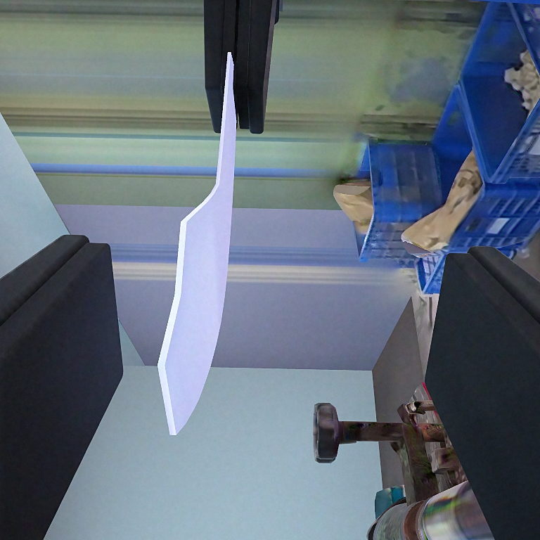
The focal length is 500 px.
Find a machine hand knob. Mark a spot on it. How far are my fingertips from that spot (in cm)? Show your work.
Where the fingertips would meet: at (275, 316), depth ≈ 7.5 cm
Machine hand knob: at (323, 442), depth ≈ 36.3 cm
Forward = object depth - fingertip depth = 36.3 - 7.5 = 28.8 cm
Right of the fingertips ≈ 3.8 cm
Down from the fingertips ≈ 11.8 cm
Total distance = √(forward² + right² + down²) = √(28.8² + 3.8² + 11.8²) = 31.4 cm
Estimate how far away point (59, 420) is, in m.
0.055
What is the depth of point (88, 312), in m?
0.063
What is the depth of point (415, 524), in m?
0.323
